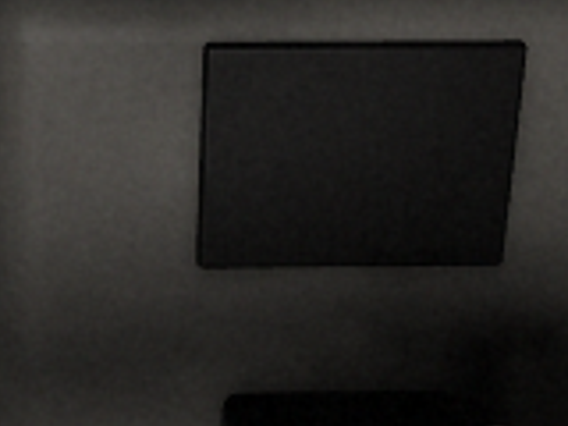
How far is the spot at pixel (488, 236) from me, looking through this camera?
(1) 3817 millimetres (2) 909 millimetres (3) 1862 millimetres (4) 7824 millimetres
2

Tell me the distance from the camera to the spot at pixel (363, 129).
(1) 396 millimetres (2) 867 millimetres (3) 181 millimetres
2

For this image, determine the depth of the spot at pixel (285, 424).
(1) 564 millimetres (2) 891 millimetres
2

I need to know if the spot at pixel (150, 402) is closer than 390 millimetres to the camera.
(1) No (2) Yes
1

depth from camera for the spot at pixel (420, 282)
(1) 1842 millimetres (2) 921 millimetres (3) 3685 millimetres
2

